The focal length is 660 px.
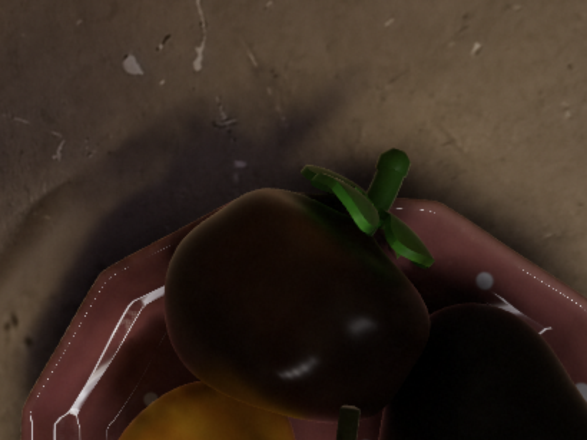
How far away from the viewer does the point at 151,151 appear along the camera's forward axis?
21.5 centimetres

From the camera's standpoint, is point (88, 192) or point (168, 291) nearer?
point (168, 291)

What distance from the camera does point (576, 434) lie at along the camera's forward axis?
15.2 centimetres

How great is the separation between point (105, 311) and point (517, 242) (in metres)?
0.127

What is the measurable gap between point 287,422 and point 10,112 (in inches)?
5.39

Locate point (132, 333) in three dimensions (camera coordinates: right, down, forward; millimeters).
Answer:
(-50, 35, 198)

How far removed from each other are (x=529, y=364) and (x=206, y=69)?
0.129 m

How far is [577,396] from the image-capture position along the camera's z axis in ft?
0.532

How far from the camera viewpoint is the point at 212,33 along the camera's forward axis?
21.4 centimetres

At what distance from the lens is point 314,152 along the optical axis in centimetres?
21.2

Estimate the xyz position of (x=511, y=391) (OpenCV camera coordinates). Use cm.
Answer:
(5.1, 4.0, 15.5)

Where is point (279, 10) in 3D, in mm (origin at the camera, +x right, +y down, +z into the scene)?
(-5, -64, 212)

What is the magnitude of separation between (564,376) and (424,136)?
0.082 m

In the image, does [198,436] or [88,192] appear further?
[88,192]

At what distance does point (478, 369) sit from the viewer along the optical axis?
0.522 ft

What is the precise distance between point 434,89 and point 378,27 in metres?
0.025

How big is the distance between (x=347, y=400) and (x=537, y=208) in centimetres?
9.5

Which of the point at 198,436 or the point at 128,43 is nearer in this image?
the point at 198,436

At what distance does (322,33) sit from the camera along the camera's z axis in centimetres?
21.2

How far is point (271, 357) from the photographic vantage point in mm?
141

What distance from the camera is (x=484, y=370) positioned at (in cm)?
15.9
